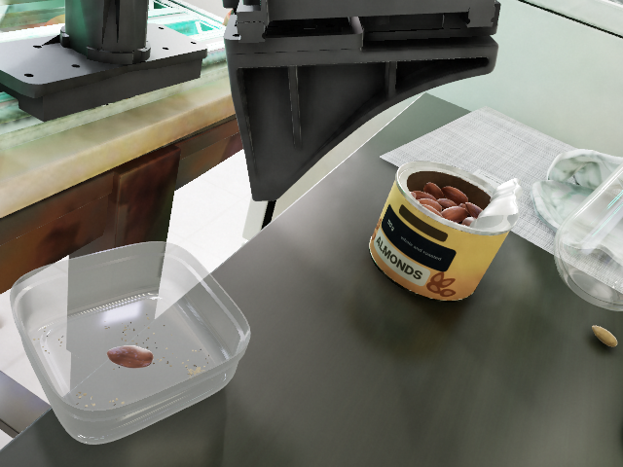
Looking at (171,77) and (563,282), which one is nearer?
(563,282)

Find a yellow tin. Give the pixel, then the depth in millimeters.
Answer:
(455, 252), 328 millimeters

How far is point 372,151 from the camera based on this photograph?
0.526 meters

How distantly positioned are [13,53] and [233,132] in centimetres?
28.9

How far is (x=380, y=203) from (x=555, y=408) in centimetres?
20.8

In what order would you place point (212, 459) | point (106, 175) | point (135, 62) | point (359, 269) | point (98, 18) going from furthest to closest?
point (106, 175)
point (135, 62)
point (98, 18)
point (359, 269)
point (212, 459)

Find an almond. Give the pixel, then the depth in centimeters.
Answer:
(126, 355), 24.3 centimeters

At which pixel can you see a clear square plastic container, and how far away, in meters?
[149, 283], 0.291 meters

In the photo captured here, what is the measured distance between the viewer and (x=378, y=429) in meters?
0.259

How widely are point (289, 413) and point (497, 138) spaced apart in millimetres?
511

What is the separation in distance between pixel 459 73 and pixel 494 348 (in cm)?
20.1

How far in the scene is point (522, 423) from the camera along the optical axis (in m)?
0.286

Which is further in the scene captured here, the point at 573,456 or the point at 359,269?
the point at 359,269

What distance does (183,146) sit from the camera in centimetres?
55.8

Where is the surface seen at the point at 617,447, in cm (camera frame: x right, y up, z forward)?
(17.2, -12.0, 29.0)

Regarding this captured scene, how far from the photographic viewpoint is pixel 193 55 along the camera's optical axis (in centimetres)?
48.7

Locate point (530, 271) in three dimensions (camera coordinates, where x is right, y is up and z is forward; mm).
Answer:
(176, -31, 417)

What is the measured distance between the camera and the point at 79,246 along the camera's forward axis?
0.489 m

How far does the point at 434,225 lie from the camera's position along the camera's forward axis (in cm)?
32.3

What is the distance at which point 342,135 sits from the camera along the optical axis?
221mm
